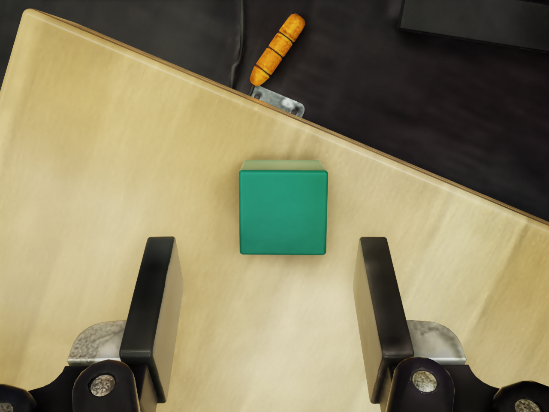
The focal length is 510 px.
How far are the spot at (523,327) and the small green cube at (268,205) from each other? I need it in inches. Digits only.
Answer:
4.2
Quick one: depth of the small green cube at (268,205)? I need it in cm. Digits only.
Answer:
14.6
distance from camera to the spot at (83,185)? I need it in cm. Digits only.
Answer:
17.2
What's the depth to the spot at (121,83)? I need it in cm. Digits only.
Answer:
16.4
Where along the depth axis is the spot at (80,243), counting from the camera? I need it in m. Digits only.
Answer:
0.176
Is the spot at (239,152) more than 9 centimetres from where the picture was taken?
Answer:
yes
